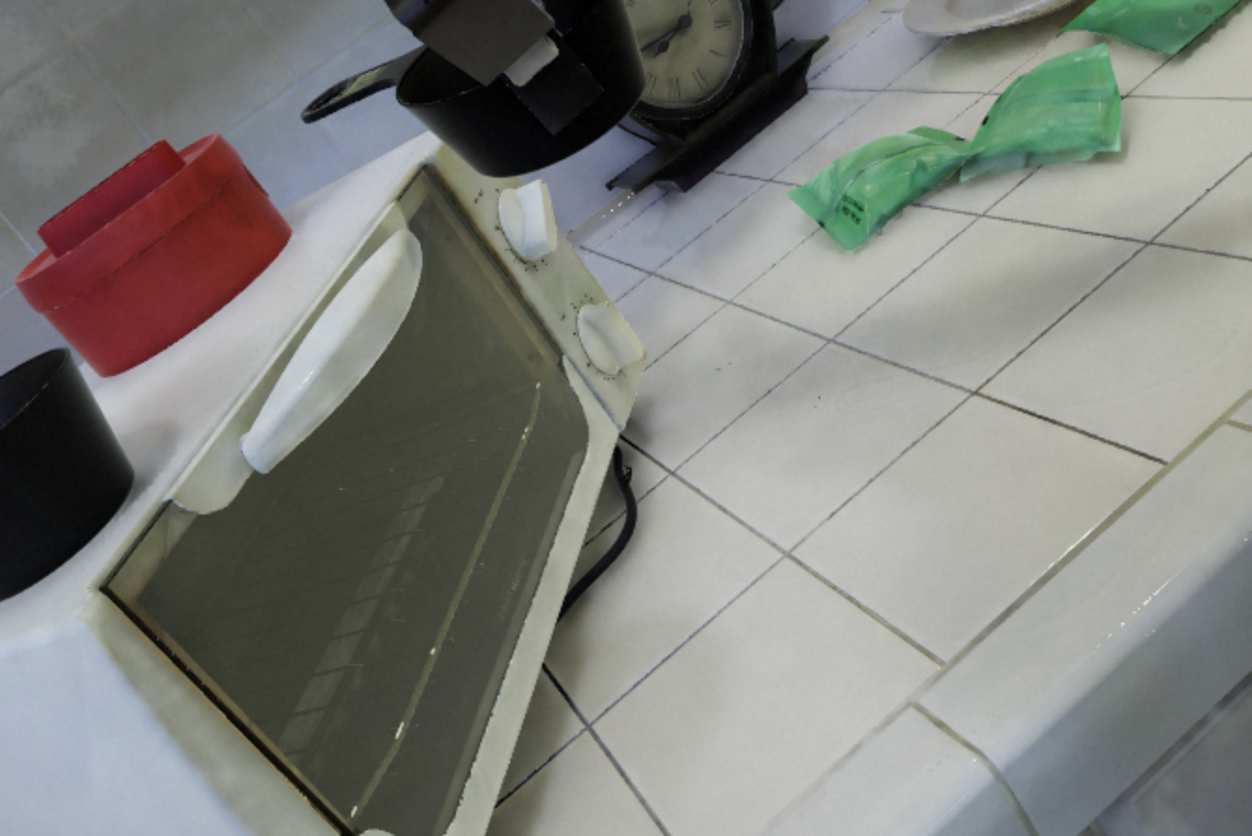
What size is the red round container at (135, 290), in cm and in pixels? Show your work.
Actual size: about 11.7 cm
Edge pixels: (50, 325), (255, 178)
Apparent size = sqrt((255 - 50)^2 + (325 - 178)^2) = 252 px
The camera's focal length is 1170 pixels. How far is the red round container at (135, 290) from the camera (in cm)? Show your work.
Distance from the camera = focal length * actual size / apparent size = 1170 * 11.7 / 252 = 54.3 cm
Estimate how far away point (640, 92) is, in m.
0.397
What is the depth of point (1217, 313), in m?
0.473
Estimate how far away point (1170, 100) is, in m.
0.626
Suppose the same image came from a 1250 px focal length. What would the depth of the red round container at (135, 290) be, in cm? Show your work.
Distance from the camera = focal length * actual size / apparent size = 1250 * 11.7 / 252 = 58.0 cm
